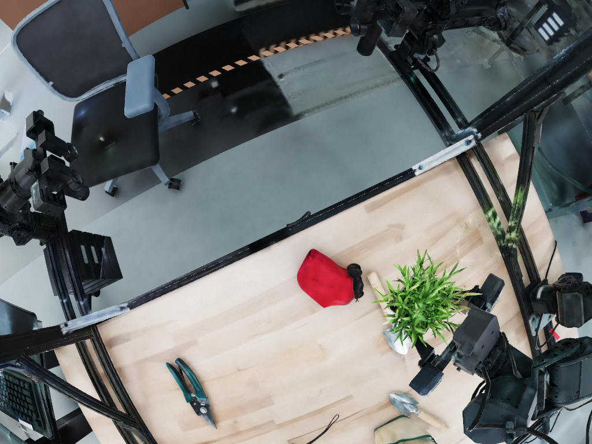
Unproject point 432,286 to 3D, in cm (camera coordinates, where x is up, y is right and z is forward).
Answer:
(-7.7, 16.3, 31.1)

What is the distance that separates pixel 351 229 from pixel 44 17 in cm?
132.0

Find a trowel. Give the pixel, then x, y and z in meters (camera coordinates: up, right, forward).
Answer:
(404, 406), at (-0.359, 0.213, 0.452)

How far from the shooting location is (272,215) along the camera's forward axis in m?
1.40

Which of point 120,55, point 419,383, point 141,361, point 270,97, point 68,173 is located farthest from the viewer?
point 270,97

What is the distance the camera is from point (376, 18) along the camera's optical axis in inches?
14.38

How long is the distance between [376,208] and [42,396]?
885 mm

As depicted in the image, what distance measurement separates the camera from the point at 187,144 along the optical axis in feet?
4.81

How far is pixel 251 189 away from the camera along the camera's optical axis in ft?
4.67

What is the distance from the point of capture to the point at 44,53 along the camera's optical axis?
709mm

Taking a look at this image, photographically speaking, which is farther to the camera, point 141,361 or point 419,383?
point 141,361

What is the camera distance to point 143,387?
0.46 meters

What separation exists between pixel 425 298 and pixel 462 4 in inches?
19.79

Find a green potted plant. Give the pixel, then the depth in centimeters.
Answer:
[426,296], 30.7 centimeters

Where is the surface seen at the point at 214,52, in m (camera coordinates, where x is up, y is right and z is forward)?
(1.076, -0.517, 1.558)

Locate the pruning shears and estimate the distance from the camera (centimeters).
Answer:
(203, 409), 44.4 centimeters

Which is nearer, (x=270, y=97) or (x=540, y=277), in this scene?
(x=540, y=277)

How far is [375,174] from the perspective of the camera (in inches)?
56.39

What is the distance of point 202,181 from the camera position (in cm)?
143.3

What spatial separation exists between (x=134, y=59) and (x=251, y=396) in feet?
4.11
